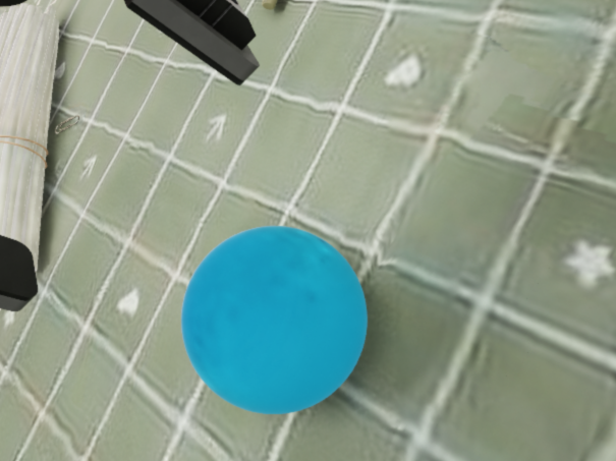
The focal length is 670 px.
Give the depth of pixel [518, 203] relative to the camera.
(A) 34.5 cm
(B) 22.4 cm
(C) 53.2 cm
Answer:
B
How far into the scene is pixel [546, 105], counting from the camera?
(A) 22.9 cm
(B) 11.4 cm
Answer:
A
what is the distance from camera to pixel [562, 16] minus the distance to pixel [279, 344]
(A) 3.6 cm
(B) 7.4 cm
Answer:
A
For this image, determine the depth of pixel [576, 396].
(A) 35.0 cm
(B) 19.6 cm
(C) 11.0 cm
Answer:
B
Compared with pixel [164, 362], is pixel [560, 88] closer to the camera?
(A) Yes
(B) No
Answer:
A
